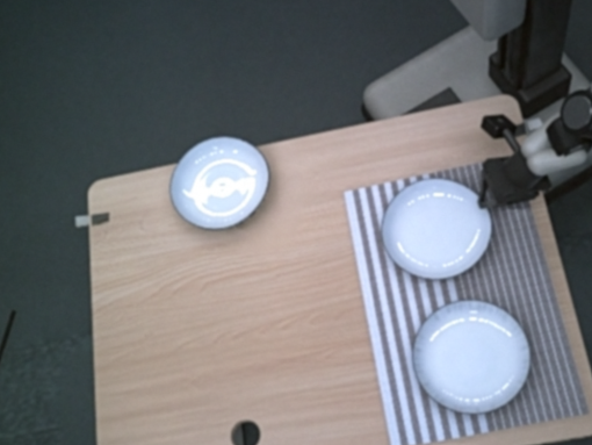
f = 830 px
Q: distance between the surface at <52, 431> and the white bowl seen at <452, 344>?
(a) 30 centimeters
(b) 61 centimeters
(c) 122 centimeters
c
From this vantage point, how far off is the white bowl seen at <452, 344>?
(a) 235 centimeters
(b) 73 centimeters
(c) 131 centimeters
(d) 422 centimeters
c
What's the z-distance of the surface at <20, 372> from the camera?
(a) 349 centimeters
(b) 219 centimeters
b
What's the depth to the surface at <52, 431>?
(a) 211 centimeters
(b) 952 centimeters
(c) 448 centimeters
a
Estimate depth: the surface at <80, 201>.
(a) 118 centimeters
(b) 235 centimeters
b
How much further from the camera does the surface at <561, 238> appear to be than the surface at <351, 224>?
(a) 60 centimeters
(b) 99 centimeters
a
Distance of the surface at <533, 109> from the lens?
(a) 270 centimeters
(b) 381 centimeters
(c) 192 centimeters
c
